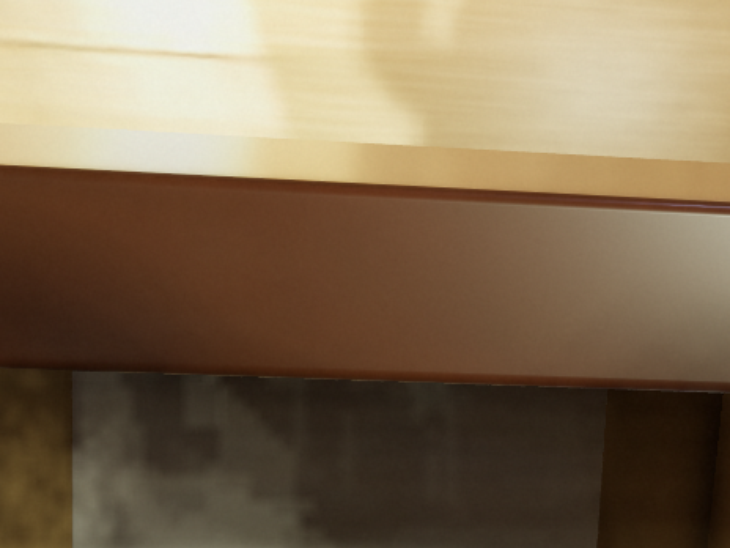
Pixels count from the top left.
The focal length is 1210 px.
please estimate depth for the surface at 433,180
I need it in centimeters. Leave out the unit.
10.1
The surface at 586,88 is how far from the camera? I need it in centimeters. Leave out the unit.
85.4
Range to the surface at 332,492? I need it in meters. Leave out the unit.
0.193
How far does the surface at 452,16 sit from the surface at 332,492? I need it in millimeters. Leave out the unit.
680
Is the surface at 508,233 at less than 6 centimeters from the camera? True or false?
false
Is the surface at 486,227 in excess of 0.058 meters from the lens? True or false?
true
